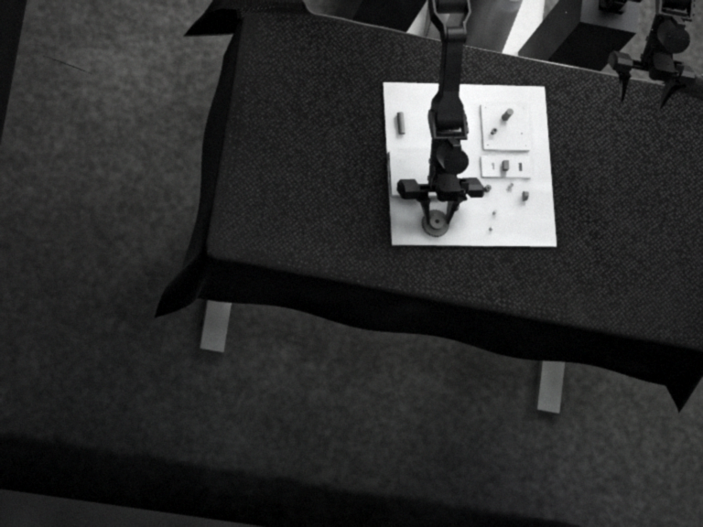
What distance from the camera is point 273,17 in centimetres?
449.0

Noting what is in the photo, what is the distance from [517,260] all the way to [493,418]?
83.3 centimetres

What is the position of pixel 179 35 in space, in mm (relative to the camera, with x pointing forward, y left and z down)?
(5281, 458, -609)

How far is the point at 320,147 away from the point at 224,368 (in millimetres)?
866

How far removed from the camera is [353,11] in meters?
4.80

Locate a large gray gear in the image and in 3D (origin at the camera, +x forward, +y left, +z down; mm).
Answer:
(434, 216), at (4421, -185, -105)

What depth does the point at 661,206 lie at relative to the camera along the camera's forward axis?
14.998 feet

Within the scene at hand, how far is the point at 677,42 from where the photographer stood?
4.15 meters

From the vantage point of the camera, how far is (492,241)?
14.619 ft

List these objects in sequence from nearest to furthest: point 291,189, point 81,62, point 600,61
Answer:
1. point 291,189
2. point 600,61
3. point 81,62

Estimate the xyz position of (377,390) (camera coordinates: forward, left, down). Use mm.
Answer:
(5142, -68, 329)

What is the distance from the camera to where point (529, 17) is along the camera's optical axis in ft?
17.23

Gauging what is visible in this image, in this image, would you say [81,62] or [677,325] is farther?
[81,62]

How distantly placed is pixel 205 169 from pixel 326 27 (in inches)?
17.02

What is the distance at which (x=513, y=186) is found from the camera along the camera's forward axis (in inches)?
177.15

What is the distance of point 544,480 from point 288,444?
2.237 feet

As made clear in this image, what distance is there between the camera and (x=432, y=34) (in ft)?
16.60

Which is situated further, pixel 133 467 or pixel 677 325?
pixel 133 467
